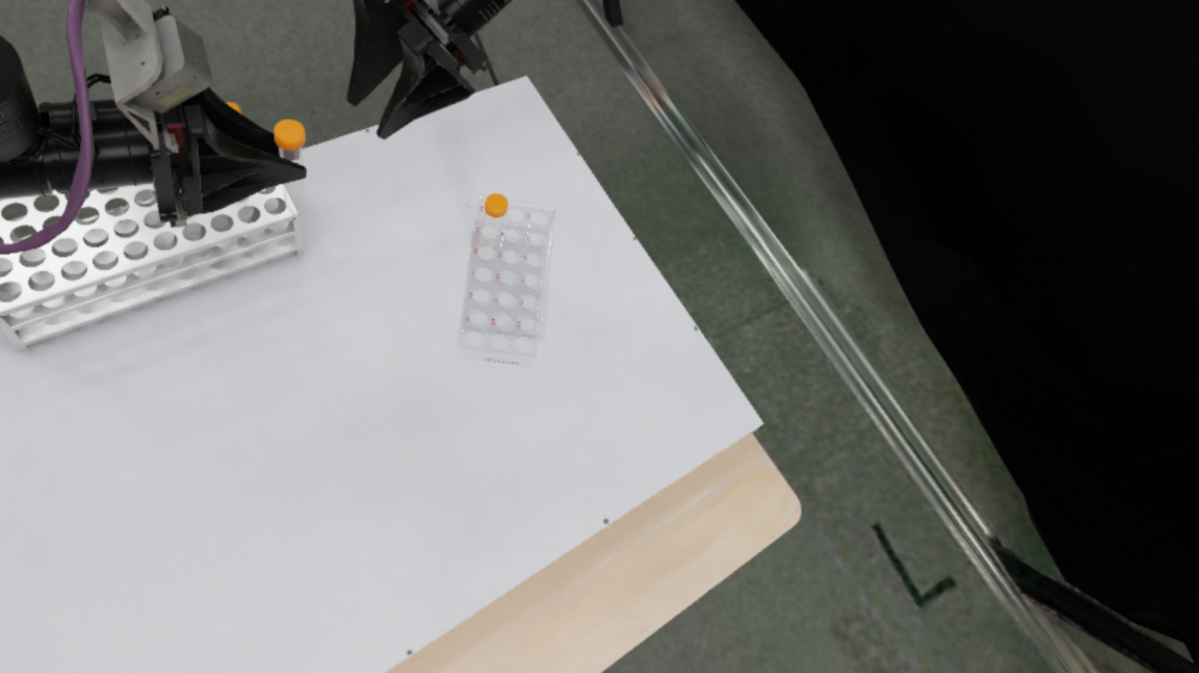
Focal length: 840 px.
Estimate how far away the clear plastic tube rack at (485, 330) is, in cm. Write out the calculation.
Actual size ≈ 16.7 cm
Edges: (498, 367), (519, 200)
Apparent size = √((519 − 498)² + (367 − 200)²) = 168 px
Depth = focal length × actual size ÷ apparent size = 840 × 16.7 ÷ 168 = 83.5 cm
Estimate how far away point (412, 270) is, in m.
0.856
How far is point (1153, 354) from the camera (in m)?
1.245
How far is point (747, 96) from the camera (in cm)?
206.9
